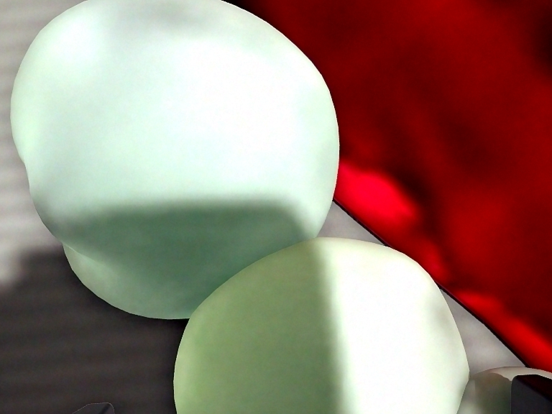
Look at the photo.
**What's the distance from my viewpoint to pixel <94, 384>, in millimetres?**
Around 138 mm.

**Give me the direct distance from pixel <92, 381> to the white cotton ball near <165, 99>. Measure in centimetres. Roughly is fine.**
Around 7 cm.

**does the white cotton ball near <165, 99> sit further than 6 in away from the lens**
No.

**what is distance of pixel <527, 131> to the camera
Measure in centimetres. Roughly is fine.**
Around 13 cm.

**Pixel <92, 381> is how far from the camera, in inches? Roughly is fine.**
Around 5 in.

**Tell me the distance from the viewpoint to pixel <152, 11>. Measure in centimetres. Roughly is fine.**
Around 12 cm.

